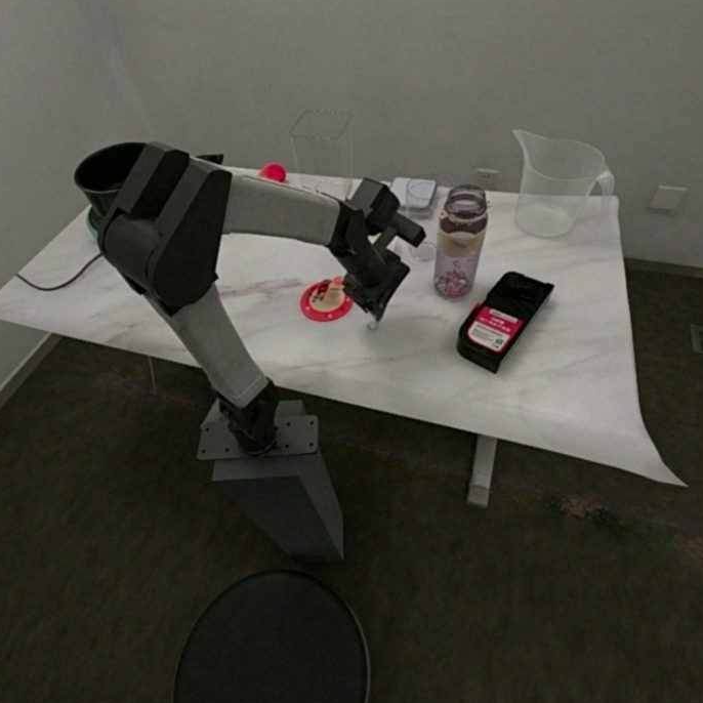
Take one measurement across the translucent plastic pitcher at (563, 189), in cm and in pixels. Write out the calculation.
True size: about 18.6 cm
Opposite edges: (562, 139), (565, 232)
Size in the image = sqrt((565 - 562)^2 + (232 - 139)^2) = 93 px
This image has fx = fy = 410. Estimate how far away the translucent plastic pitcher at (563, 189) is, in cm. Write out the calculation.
Depth = focal length * true size / size in the image = 410 * 18.6 / 93 = 82.0 cm
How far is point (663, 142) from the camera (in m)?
1.419
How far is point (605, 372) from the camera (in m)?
0.710
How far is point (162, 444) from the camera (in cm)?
152.3
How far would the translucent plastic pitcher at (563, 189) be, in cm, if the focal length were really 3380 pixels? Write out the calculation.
Depth = focal length * true size / size in the image = 3380 * 18.6 / 93 = 676.0 cm
